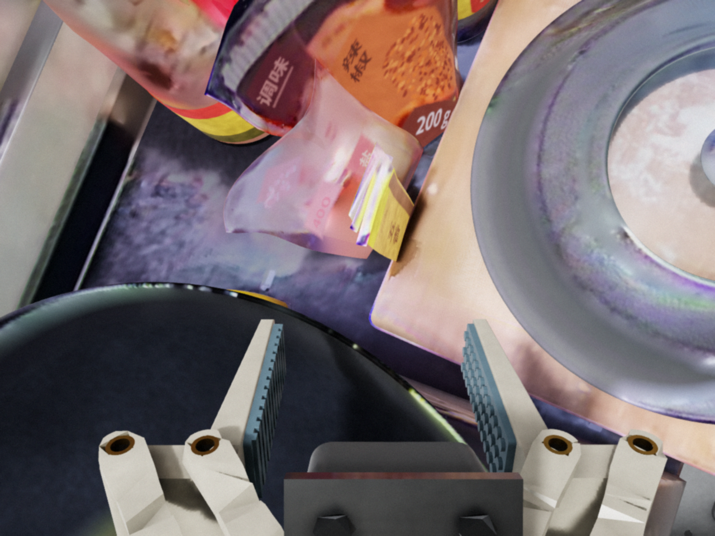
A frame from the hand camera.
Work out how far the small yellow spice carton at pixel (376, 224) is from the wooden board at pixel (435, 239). 98 mm
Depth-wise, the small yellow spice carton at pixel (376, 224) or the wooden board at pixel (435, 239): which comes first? the small yellow spice carton
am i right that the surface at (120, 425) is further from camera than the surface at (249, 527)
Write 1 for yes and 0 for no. 1
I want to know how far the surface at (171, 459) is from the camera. 123 mm
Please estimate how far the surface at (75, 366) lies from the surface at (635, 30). 411 mm
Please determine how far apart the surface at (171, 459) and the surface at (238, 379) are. 31 mm
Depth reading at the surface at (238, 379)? 151 mm
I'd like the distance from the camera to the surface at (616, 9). 414 mm
